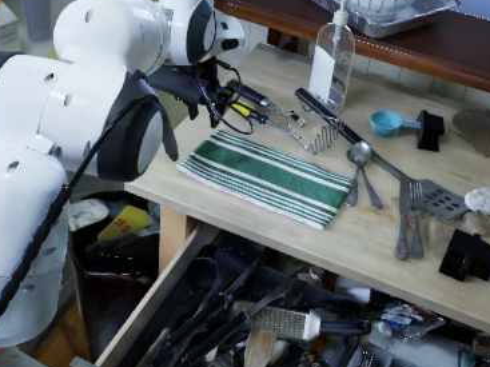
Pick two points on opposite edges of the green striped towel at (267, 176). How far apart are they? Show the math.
Real size ≈ 31.9 cm
Edges: (196, 148), (340, 205)
Size in the image = sqrt((340 - 196)^2 + (205 - 148)^2) = 155 px
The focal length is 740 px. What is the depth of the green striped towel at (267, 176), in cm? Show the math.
Distance = focal length * real size / size in the image = 740 * 31.9 / 155 = 152.3 cm
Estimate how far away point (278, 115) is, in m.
1.663
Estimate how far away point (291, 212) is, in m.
1.395
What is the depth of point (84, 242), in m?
1.981
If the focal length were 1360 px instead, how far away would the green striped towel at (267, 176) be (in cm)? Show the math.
Distance = focal length * real size / size in the image = 1360 * 31.9 / 155 = 279.9 cm
